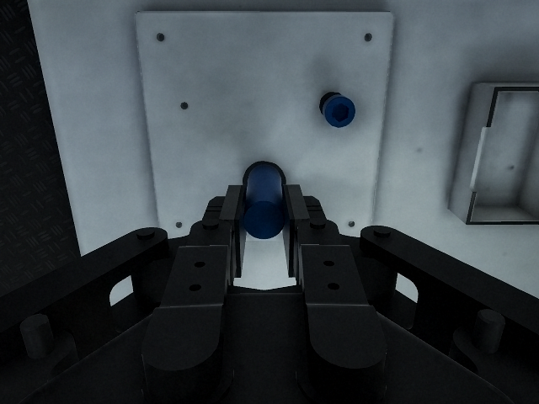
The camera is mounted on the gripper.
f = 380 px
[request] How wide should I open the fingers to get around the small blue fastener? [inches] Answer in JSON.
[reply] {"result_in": 0.5}
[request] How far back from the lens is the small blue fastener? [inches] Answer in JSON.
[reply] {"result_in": 6.6}
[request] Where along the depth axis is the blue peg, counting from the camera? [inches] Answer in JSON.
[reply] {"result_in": 5.8}
